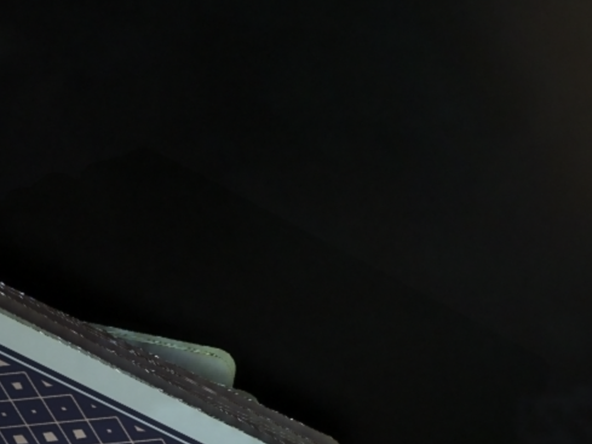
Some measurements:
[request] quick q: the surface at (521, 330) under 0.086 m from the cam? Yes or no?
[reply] No.
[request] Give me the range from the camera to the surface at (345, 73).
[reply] Around 0.171 m.
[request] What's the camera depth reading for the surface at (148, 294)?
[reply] Around 0.180 m.
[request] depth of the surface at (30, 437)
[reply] Around 0.164 m.
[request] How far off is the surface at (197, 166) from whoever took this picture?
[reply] Around 0.175 m.
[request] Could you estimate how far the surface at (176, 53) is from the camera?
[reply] Around 0.171 m.
